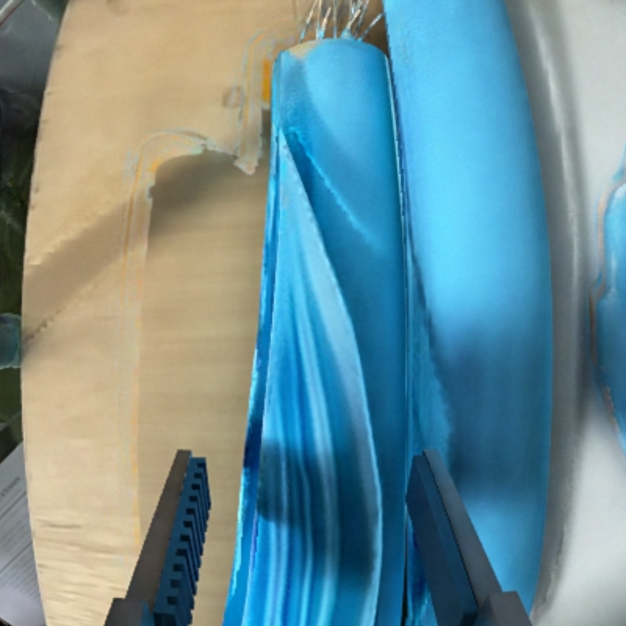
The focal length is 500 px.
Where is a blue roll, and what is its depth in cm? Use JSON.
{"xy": [329, 390], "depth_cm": 11.8}
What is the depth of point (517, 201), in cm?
13.2
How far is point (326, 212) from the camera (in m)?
0.137
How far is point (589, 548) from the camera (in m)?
0.158
